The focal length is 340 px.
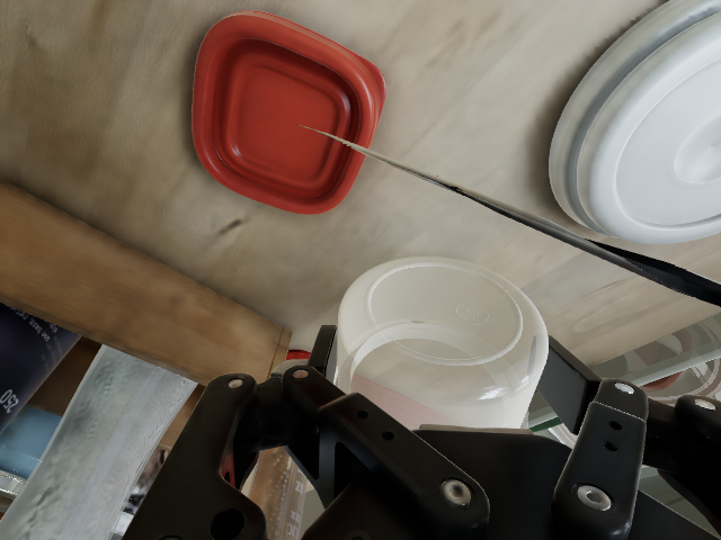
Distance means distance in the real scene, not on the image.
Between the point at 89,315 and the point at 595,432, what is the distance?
0.19 meters

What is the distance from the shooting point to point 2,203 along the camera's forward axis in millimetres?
154

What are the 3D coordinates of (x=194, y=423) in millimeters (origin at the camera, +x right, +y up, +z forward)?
(-41, -38, 84)

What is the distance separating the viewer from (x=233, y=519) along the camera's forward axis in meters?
0.06

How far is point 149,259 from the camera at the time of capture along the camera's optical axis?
185 millimetres

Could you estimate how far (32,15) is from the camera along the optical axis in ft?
0.39

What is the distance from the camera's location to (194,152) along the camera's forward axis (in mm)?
148

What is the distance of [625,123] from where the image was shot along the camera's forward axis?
4.41 inches

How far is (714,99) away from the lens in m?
0.11

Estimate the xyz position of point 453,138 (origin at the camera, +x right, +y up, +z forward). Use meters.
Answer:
(0.038, 0.053, 0.139)

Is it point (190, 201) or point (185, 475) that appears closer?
point (185, 475)

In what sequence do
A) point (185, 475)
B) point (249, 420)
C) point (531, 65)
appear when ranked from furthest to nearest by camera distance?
point (531, 65) → point (249, 420) → point (185, 475)

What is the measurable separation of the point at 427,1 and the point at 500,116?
0.156 ft

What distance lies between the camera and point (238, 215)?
167 millimetres

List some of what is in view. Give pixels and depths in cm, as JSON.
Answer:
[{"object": "red lid", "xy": [268, 95], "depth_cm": 12.7}]

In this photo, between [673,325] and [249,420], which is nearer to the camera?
[249,420]

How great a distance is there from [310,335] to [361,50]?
0.528 ft

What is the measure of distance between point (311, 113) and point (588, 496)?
0.14 meters
